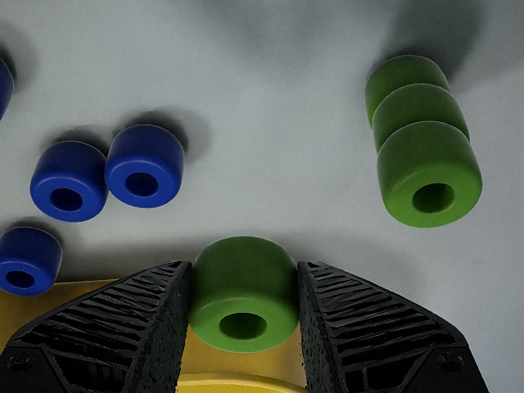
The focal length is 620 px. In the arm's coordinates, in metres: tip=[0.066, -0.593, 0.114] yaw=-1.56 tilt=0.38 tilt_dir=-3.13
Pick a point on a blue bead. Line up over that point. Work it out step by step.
Blue bead: pixel (144, 152)
Going straight down, the gripper lands at: (249, 94)
Offset right in the image ≈ -0.036 m
Offset up in the image ≈ -0.012 m
Image right, in the arm's axes = (cos(yaw), sin(yaw)) = (cos(-1.56), sin(-1.56)) = (0.011, -1.000)
Image up, in the arm's axes = (-sin(yaw), cos(yaw)) = (1.000, 0.011)
Move = offset right * image right + offset up * image up = -0.036 * (0.011, -1.000) + (-0.012) * (1.000, 0.011) = (-0.012, 0.036) m
Target = tip + move = (0.066, -0.593) + (-0.012, 0.036) = (0.054, -0.557) m
Length of the move = sqrt((-0.012)^2 + 0.036^2) = 0.038 m
Lined up already (within 0.02 m)? 0.038 >= 0.02, so no
